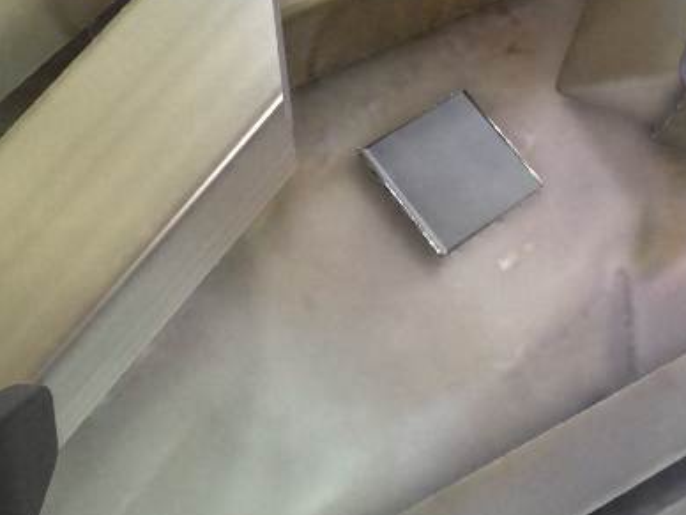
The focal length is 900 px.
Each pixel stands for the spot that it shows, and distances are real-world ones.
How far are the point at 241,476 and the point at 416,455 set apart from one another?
0.055 meters

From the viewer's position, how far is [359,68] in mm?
320

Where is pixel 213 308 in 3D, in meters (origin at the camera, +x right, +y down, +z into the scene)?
(-0.042, 0.017, 0.296)

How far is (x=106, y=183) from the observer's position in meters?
0.209

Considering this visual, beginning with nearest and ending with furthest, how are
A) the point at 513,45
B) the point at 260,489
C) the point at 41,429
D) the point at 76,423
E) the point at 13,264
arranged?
the point at 41,429 → the point at 13,264 → the point at 76,423 → the point at 260,489 → the point at 513,45

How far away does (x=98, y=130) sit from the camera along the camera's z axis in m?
0.213

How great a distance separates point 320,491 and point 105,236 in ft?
0.382

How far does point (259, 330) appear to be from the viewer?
294mm

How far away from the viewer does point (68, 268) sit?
20.4cm

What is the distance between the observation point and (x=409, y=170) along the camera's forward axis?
0.307m

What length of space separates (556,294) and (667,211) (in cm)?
4.9

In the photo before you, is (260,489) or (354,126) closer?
(260,489)

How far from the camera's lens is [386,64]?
0.321m

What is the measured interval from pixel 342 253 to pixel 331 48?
6.9 centimetres

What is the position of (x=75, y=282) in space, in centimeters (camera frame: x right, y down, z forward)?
(-6.0, 0.6, 20.3)

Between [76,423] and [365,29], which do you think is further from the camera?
[365,29]

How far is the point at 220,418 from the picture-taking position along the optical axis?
28.6 cm
